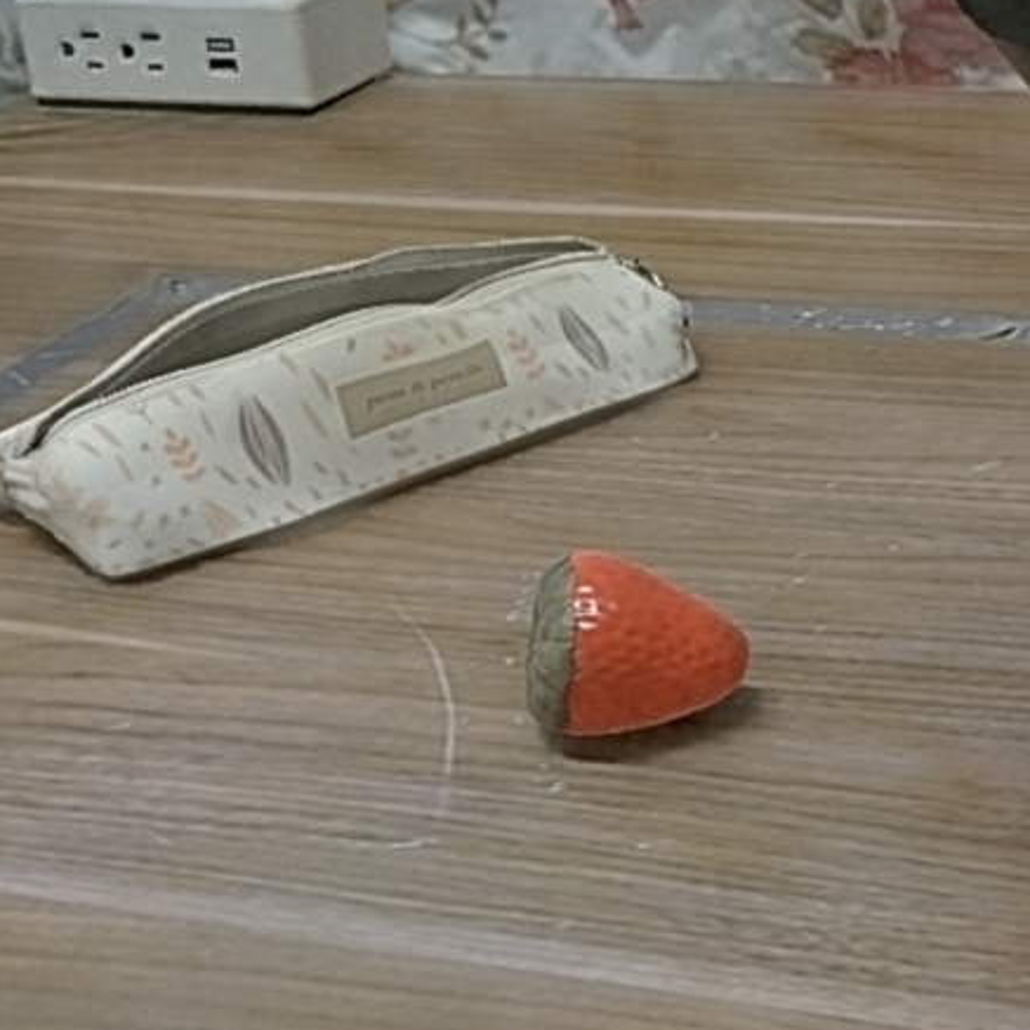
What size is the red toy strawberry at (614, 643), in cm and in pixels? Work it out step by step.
Physical size ≈ 4.9 cm
Endpoints: (528, 643), (746, 643)
Apparent size = 746 - 528 = 218 px
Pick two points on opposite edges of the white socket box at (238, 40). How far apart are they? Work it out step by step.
Physical size ≈ 15.5 cm
Endpoints: (21, 36), (388, 44)
Apparent size = √((388 - 21)² + (44 - 36)²) = 367 px
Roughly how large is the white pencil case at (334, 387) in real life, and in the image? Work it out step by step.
Physical size ≈ 20.4 cm
Endpoints: (7, 512), (650, 268)
Apparent size = √((650 - 7)² + (512 - 268)²) = 688 px
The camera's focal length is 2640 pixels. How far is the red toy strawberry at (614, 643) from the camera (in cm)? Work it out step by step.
Depth = focal length × physical size / apparent size = 2640 × 4.9 / 218 = 59.3 cm
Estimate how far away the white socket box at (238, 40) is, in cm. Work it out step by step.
Depth = focal length × physical size / apparent size = 2640 × 15.5 / 367 = 111.5 cm
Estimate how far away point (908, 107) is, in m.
1.056
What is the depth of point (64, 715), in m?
0.624
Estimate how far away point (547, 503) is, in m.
0.720
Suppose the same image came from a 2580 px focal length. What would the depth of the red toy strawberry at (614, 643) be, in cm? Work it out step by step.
Depth = focal length × physical size / apparent size = 2580 × 4.9 / 218 = 58.0 cm
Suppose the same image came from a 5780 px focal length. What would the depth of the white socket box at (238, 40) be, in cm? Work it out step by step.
Depth = focal length × physical size / apparent size = 5780 × 15.5 / 367 = 244.1 cm
